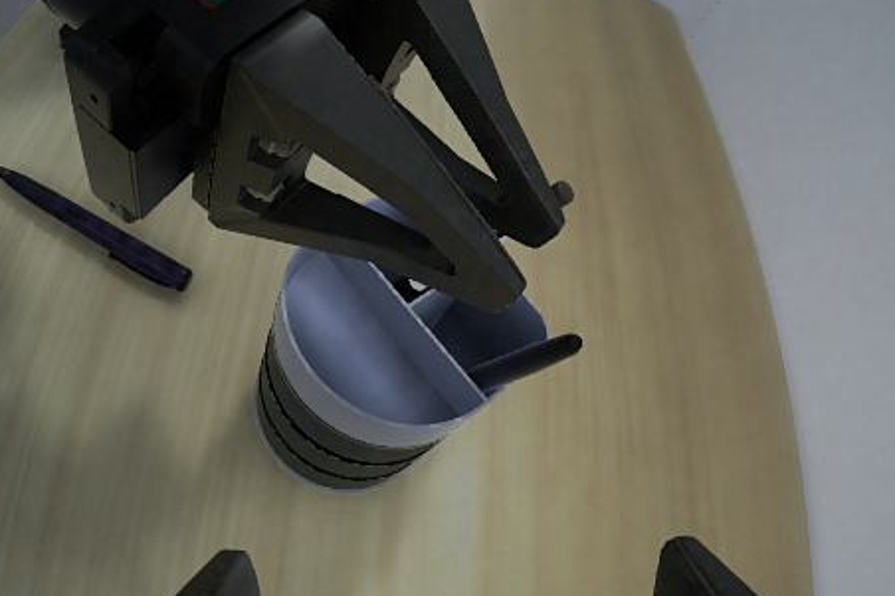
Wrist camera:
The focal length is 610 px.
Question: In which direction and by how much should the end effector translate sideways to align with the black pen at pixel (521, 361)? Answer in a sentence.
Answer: With respect to the gripper tips, the lateral displacement of the black pen at pixel (521, 361) is 2.0 centimetres to the right.

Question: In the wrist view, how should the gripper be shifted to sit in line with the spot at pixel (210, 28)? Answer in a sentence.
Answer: The in-plane displacement between the gripper axis and the spot at pixel (210, 28) amounts to 4.4 centimetres to the left and 8.4 centimetres up.

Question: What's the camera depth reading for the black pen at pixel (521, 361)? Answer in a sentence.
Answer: The black pen at pixel (521, 361) appears at a camera distance of 16.5 centimetres.

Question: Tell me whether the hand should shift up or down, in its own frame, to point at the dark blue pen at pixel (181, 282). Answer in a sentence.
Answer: In the gripper's own frame, pointing straight at the dark blue pen at pixel (181, 282) requires the gripper to move down.

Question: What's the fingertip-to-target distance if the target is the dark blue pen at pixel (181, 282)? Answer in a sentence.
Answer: Measured from the fingertips, the dark blue pen at pixel (181, 282) is 21.6 centimetres away.

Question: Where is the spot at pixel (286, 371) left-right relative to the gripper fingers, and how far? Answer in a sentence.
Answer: The lateral move that lines the hand up with the spot at pixel (286, 371) is 5.1 centimetres to the left.

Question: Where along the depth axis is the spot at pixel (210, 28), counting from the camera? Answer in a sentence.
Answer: The spot at pixel (210, 28) has a depth from the camera of 9.5 centimetres.

